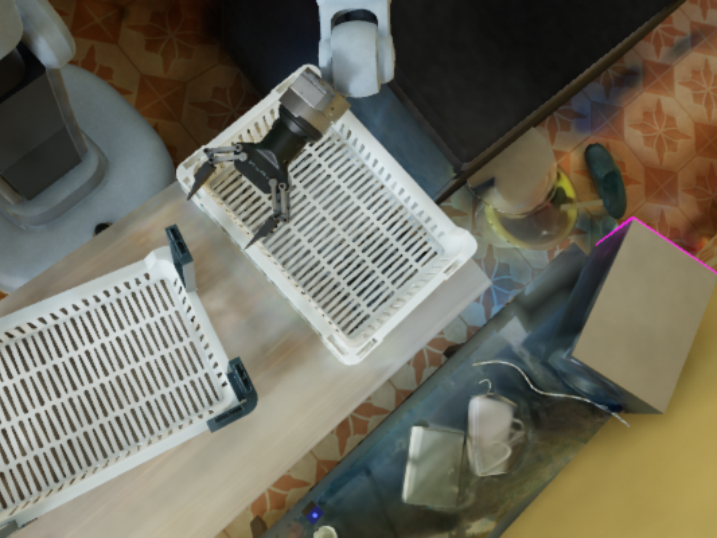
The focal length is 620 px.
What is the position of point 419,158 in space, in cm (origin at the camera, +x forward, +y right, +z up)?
(141.0, 13.7, 25.1)

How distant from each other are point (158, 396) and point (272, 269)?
28.4 cm

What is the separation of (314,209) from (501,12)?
2.185 ft

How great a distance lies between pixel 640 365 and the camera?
1.314m

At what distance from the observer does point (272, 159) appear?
2.716 ft

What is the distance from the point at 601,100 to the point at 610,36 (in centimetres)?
85.7

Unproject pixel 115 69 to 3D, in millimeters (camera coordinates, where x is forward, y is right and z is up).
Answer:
(1890, -730, 600)

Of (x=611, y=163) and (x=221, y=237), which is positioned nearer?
(x=221, y=237)

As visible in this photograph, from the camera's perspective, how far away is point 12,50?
2.906ft

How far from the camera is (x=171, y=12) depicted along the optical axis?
1.965 m

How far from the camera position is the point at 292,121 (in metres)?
0.803

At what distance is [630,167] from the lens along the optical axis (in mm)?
2207

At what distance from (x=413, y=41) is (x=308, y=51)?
1.014ft

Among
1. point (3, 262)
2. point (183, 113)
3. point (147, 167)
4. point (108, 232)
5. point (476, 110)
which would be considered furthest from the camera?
point (183, 113)

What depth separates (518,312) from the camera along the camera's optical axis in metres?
1.558

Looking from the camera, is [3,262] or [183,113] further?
[183,113]

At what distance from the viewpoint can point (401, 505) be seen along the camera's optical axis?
1401mm
